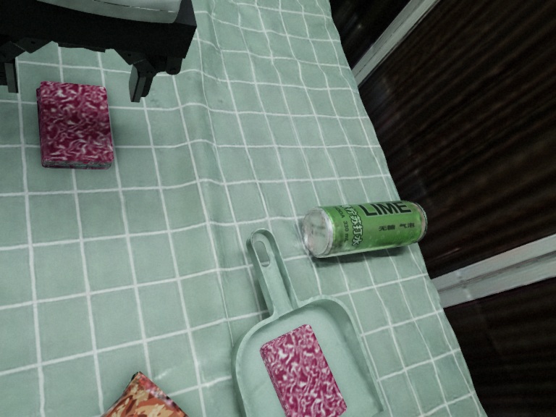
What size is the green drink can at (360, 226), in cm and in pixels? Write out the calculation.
Real size ≈ 15.2 cm
Edge pixels: (302, 234), (427, 218)
Apparent size = √((427 − 302)² + (234 − 218)²) = 126 px
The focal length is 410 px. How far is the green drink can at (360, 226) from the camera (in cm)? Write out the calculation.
Distance = focal length × real size / apparent size = 410 × 15.2 / 126 = 49.5 cm
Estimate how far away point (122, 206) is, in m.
0.389
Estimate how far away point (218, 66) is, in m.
0.518
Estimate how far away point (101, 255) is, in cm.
36.3
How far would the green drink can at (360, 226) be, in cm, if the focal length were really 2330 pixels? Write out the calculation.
Distance = focal length × real size / apparent size = 2330 × 15.2 / 126 = 281.1 cm
